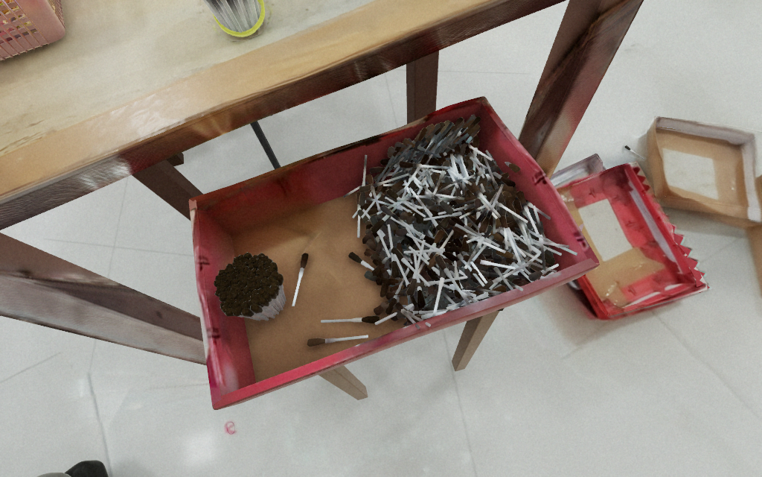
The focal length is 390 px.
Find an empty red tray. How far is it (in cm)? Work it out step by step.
Position in the image: (629, 263)
Opposite edges: (601, 172), (654, 304)
Size in pixels = √((654 - 601)² + (304 - 172)²) = 142 px
Actual size ≈ 34.3 cm
Distance from the camera = focal length · actual size / size in pixels = 390 · 34.3 / 142 = 94.2 cm
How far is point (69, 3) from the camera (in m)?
0.389
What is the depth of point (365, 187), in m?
0.433
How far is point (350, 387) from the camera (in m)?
0.663
